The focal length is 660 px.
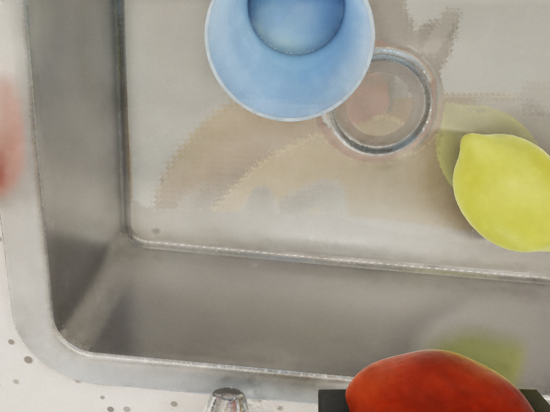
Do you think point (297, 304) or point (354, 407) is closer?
point (354, 407)

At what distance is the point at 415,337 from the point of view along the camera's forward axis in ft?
0.832

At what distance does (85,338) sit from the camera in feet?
0.789

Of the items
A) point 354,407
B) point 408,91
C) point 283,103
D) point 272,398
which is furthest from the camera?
point 408,91

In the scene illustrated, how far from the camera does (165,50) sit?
0.843ft

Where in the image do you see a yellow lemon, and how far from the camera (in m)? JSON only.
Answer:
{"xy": [496, 178], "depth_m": 0.235}

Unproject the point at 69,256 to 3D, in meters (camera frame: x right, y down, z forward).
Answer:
(-0.074, 0.018, 0.238)

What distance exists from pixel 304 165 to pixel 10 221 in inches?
4.57

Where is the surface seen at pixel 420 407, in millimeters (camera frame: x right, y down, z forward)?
(29, 40, 132)

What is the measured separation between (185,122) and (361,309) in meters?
0.104

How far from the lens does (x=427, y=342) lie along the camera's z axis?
0.826 ft

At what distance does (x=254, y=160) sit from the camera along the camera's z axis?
10.79 inches

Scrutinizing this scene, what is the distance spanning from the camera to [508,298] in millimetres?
277

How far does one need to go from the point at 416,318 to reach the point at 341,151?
7.3cm

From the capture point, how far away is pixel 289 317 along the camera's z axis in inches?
10.19

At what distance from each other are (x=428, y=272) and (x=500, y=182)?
67mm

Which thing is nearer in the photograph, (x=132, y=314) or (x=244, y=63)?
(x=244, y=63)

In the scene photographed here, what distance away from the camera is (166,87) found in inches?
10.36
